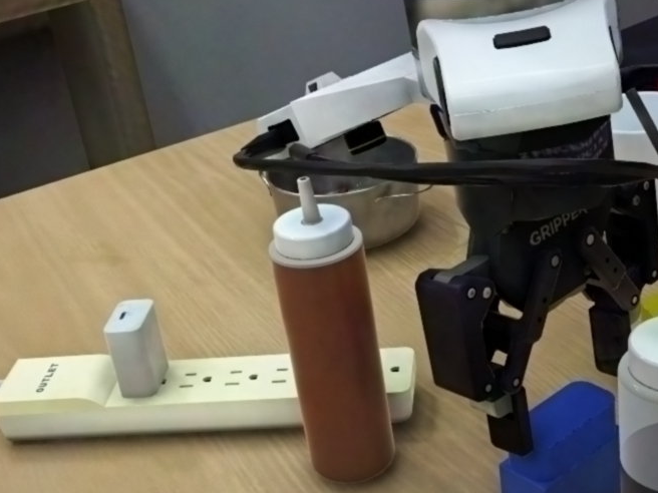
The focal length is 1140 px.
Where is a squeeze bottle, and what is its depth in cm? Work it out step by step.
Position in the image: (346, 337)
Edge pixels: (291, 364), (380, 349)
Size in pixels = √((380 - 291)² + (364 - 349)²) = 90 px
Actual size ≈ 4.8 cm
Distance = focal length · actual size / size in pixels = 1140 · 4.8 / 90 = 60.8 cm
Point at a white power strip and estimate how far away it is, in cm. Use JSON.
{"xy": [33, 393], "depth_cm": 69.6}
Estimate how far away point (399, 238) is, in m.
0.884
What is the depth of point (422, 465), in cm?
63.8
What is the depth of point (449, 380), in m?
0.509
